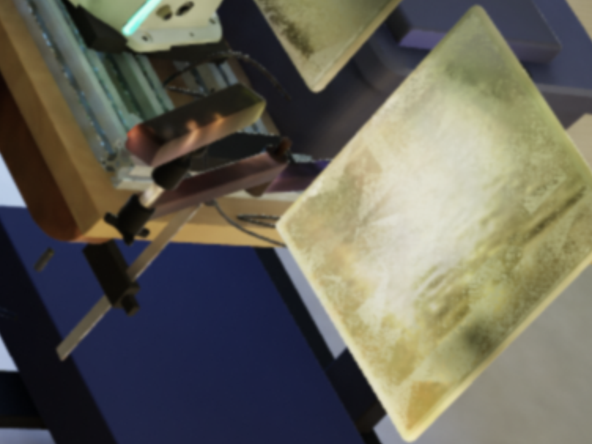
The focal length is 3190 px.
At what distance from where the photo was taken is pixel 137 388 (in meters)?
4.066

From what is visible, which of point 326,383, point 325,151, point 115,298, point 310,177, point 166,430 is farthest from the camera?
point 326,383

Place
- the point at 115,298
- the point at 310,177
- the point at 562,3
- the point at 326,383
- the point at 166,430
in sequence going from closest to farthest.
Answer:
the point at 310,177, the point at 115,298, the point at 562,3, the point at 166,430, the point at 326,383

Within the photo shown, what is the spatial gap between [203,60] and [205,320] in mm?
960

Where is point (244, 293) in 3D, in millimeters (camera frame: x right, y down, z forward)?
(-70, 98, 4362)

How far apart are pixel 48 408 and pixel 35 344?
0.282 feet

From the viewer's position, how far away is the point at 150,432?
401.9cm

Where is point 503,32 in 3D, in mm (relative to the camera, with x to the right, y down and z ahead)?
(231, -212, 3562)

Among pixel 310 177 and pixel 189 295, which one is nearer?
pixel 310 177

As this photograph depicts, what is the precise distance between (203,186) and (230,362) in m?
1.349

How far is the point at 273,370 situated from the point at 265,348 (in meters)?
0.039

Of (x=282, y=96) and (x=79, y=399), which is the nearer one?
(x=282, y=96)

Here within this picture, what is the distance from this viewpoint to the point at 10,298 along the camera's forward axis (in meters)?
4.110

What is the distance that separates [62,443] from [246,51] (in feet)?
2.252

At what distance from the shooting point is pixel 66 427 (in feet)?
13.207

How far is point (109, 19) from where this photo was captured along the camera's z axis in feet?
11.064

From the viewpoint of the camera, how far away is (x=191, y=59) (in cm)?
346.4

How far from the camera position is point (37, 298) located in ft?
13.368

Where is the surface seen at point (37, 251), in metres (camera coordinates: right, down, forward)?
(-0.336, 0.038, 4.134)

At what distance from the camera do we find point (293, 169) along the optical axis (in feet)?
10.026

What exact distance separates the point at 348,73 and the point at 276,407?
85.8 cm

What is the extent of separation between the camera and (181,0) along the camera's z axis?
11.183 ft
